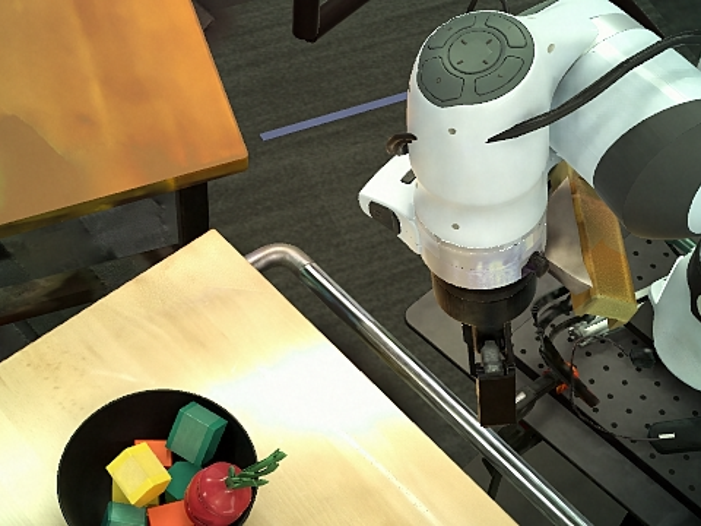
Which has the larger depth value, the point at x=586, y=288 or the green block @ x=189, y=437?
the green block @ x=189, y=437

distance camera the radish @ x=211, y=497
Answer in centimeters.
110.5cm

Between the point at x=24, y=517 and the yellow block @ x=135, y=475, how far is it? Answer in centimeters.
12.6cm

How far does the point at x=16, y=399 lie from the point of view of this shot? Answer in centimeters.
124.8cm

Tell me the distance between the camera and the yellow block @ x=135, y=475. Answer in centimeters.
112.6cm

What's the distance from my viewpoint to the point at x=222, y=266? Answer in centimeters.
135.4cm

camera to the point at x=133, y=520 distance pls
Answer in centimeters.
113.5cm

